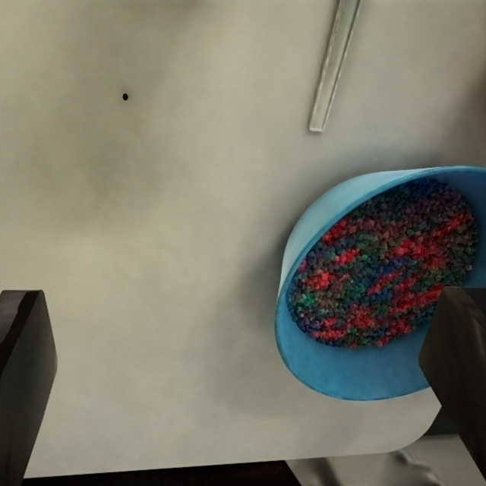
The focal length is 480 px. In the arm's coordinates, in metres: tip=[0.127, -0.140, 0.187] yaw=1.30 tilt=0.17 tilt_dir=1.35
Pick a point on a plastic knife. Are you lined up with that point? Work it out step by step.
Plastic knife: pixel (346, 23)
Where the gripper would land: (151, 91)
Error right in the picture ≈ 0.110 m
Error up in the picture ≈ 0.033 m
Picture right, in the arm's axes = (cos(yaw), sin(yaw)) = (cos(1.30), sin(1.30)) = (0.267, 0.964)
Picture up, in the arm's axes = (-sin(yaw), cos(yaw)) = (-0.964, 0.267)
Move = error right * picture right + error up * picture up = 0.110 * (0.267, 0.964) + 0.033 * (-0.964, 0.267) = (-0.002, 0.115) m
Goal = tip + move = (0.127, -0.140) + (-0.002, 0.115) = (0.125, -0.025) m
Length of the move = sqrt((-0.002)^2 + 0.115^2) = 0.115 m
Lined up (within 0.02 m)? 0.115 >= 0.02, so no
